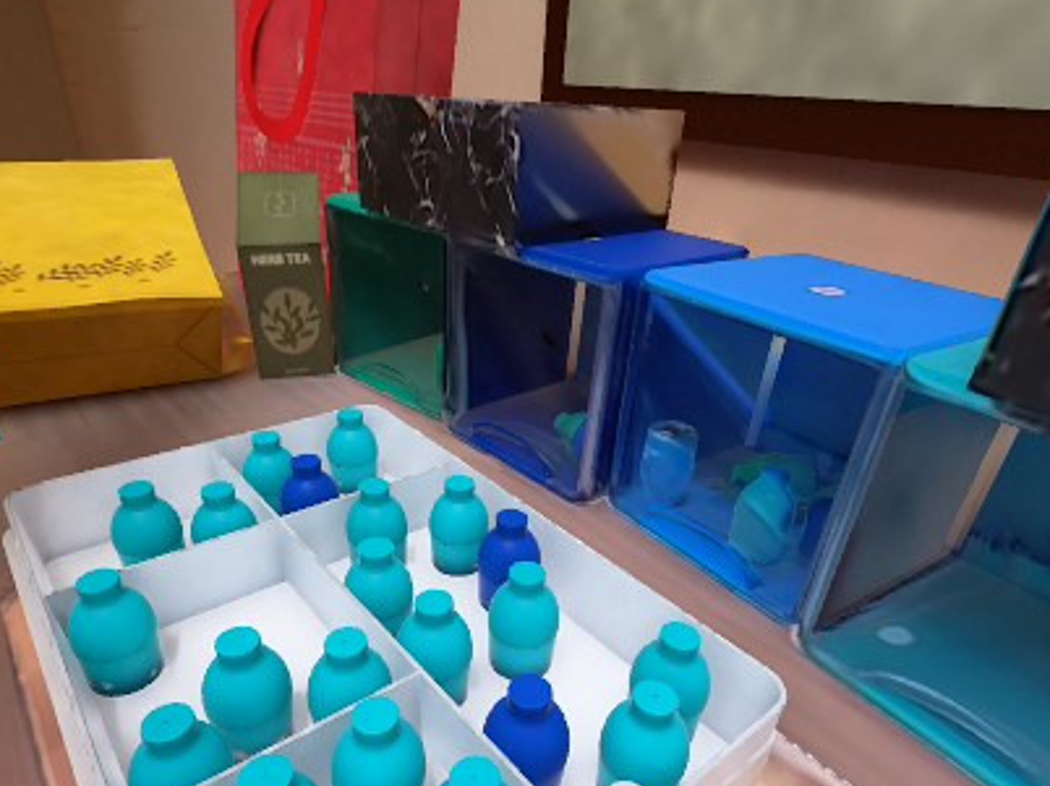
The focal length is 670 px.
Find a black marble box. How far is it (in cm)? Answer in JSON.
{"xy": [521, 157], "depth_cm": 30.2}
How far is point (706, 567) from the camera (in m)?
0.31
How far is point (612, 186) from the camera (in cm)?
35.1
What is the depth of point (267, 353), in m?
0.46
